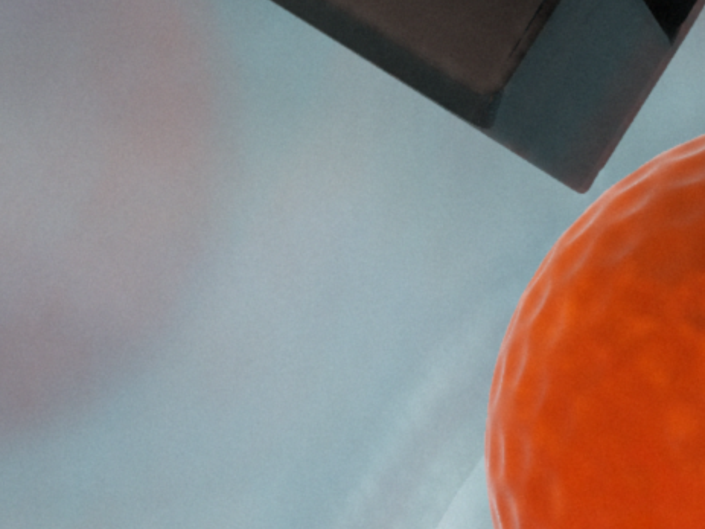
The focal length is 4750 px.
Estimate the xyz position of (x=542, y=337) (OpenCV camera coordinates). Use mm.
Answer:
(12, 5, 295)

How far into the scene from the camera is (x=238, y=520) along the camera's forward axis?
31.2 cm

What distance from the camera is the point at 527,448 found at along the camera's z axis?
294 millimetres

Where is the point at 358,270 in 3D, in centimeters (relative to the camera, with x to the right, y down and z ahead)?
(0.0, 0.0, 31.7)

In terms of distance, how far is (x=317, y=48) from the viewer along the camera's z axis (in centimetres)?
30.0

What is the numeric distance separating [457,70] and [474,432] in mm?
134

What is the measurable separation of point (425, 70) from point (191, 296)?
0.311ft

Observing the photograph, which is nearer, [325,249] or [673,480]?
[673,480]

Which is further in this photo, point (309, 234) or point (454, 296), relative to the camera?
point (454, 296)

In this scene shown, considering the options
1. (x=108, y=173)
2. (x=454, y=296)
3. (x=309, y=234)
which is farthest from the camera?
(x=454, y=296)

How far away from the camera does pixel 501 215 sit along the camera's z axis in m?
0.329

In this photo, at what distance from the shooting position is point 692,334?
28.6 cm

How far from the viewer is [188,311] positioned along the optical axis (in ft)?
0.967

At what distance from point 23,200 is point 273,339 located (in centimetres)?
4.1

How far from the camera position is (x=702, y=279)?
287 mm

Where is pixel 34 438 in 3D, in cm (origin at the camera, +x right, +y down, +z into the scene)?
(-1.9, 1.0, 28.1)

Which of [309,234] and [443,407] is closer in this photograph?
[309,234]

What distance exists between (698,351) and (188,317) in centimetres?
3.3

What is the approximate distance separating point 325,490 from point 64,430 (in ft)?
0.141

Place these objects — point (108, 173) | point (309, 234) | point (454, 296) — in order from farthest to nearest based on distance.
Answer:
point (454, 296) > point (309, 234) > point (108, 173)

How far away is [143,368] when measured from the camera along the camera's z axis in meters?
0.292

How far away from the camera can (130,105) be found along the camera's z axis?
27.9 cm

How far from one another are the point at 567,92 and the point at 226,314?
0.078 meters
